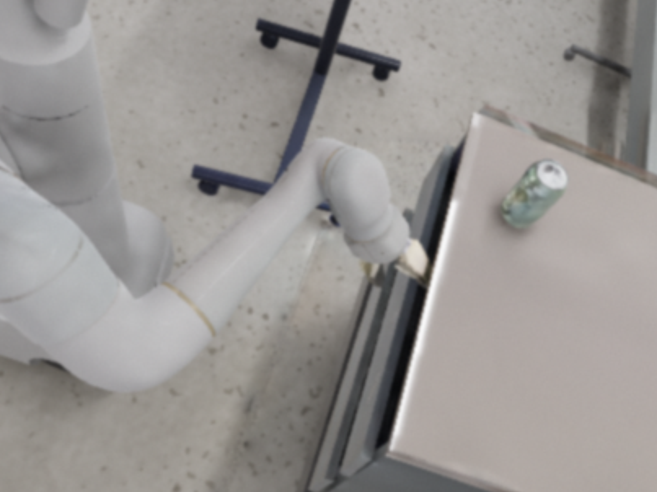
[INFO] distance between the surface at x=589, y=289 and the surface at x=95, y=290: 751 mm
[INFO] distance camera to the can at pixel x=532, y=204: 1022 mm
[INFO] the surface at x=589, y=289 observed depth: 1070 mm
